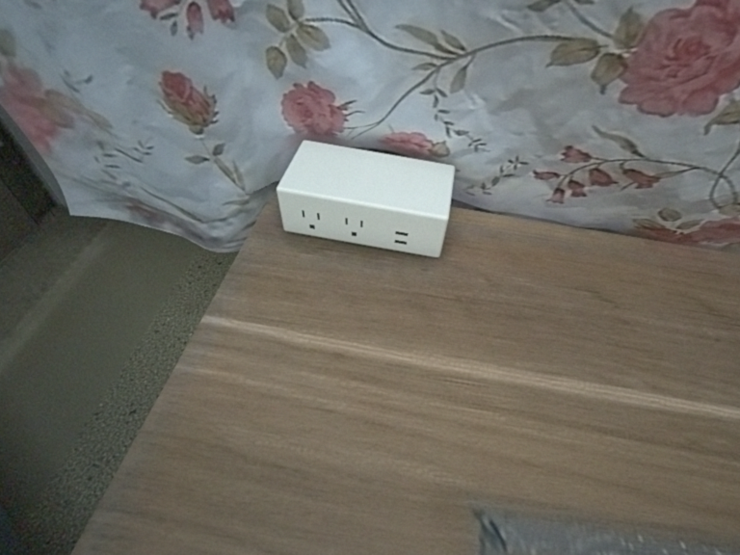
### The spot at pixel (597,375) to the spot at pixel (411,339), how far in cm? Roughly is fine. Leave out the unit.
14

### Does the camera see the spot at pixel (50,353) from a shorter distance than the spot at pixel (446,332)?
No

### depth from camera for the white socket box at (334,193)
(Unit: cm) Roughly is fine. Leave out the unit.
34

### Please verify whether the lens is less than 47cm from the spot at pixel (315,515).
Yes

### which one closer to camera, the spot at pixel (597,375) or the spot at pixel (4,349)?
spot at pixel (597,375)

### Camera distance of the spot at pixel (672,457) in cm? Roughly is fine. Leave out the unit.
26

